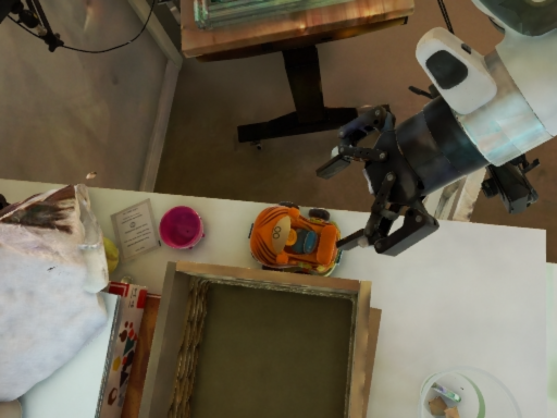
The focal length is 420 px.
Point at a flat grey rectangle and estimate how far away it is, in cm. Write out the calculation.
Pixel: (127, 230)
Opposite edges: (129, 206), (141, 255)
Apparent size = √((141 - 129)² + (255 - 206)²) = 50 px
Actual size ≈ 7.7 cm
Depth = focal length · actual size / apparent size = 420 · 7.7 / 50 = 64.7 cm
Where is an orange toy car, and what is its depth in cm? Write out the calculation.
Pixel: (316, 237)
Opposite edges: (293, 266), (299, 209)
Apparent size = √((299 - 293)² + (266 - 209)²) = 57 px
Actual size ≈ 7.2 cm
Depth = focal length · actual size / apparent size = 420 · 7.2 / 57 = 53.1 cm
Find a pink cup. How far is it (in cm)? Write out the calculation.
Pixel: (184, 222)
Opposite edges: (166, 213), (196, 243)
Apparent size = √((196 - 166)² + (243 - 213)²) = 42 px
Actual size ≈ 6.1 cm
Depth = focal length · actual size / apparent size = 420 · 6.1 / 42 = 61.0 cm
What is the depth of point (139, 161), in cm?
172.7
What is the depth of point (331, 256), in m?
0.500
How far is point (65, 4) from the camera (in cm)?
122.6
